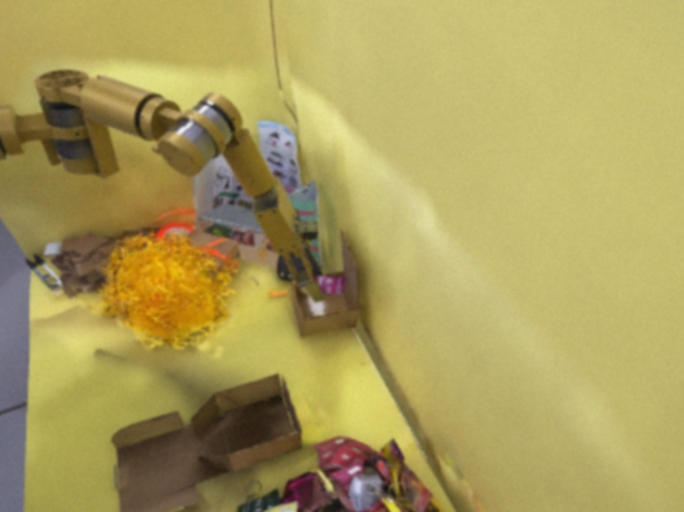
**Which one's nearer, the surface at (327, 472) or the white printed sheet at (271, 141)?**
the surface at (327, 472)

**Report the depth difference of the open brown cardboard box at (232, 443) with respect to the surface at (153, 110).**
11.6 centimetres

**If I'm looking through this camera, how far away is the shredded paper tuft at (181, 257)?**
106.3 centimetres

**The surface at (327, 316) vs the surface at (407, 495): how much deeper into the scene is the first?**
28.0 centimetres

